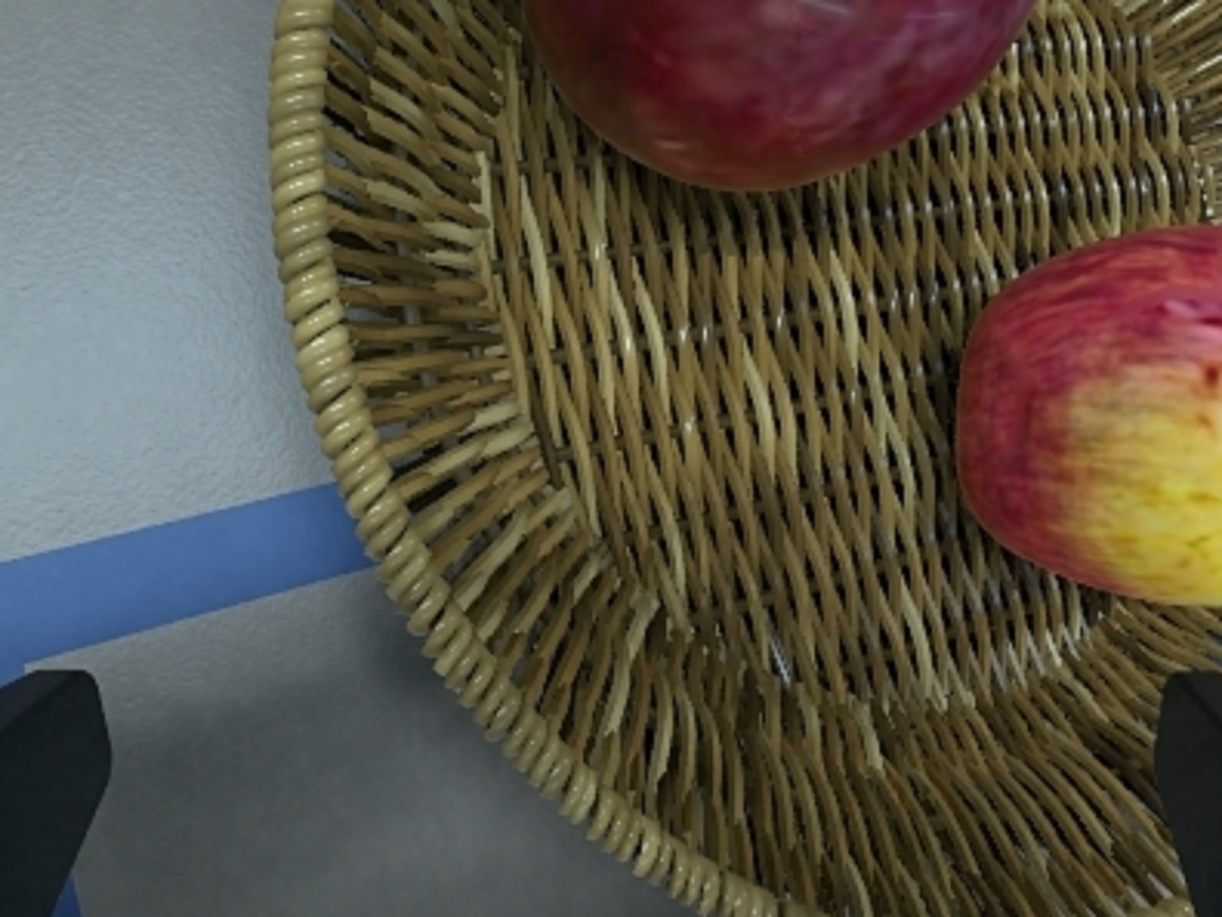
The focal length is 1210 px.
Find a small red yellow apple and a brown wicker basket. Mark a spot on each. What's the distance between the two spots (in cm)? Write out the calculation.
Small red yellow apple: pixel (1217, 461), depth ≈ 18.0 cm
Brown wicker basket: pixel (674, 443), depth ≈ 21.8 cm
Difference in the image plane ≈ 8.3 cm
Depth difference = 21.8 − 18.0 = 3.8 cm
Straight-line distance = √(difference in the image plane² + depth difference²) = √(8.3² + 3.8²) = 9.1 cm
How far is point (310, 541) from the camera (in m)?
0.193
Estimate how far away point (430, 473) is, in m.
0.167
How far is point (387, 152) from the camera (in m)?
0.175
